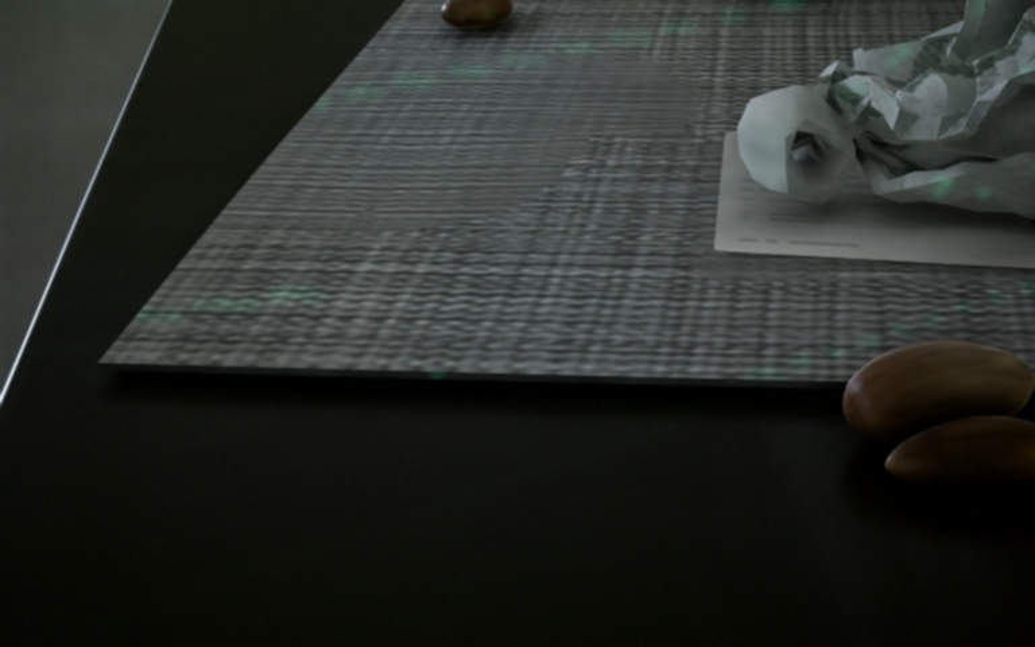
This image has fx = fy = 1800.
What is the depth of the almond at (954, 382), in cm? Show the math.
Actual span ≈ 2.2 cm
Opposite edges: (843, 409), (1028, 365)
Span in the image = √((1028 − 843)² + (409 − 365)²) = 190 px
Distance = focal length × actual span / span in the image = 1800 × 2.2 / 190 = 20.8 cm
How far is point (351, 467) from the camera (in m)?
0.204
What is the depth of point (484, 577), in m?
0.181
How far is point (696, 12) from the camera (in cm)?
37.8
